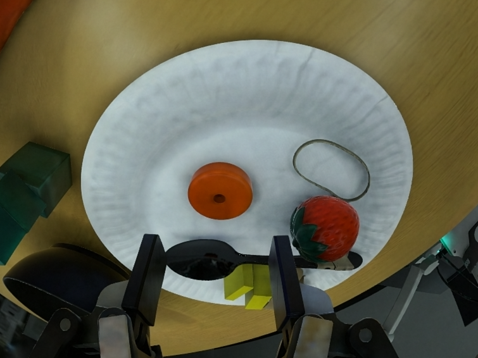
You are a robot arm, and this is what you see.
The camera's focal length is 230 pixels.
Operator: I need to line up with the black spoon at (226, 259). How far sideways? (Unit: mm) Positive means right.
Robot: 4
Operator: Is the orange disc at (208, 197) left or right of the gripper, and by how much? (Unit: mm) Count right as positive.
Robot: -6
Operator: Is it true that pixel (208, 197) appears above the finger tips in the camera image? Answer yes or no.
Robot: yes
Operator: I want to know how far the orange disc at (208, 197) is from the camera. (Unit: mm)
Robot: 128
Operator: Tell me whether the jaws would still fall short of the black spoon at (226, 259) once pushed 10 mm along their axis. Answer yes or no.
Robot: yes
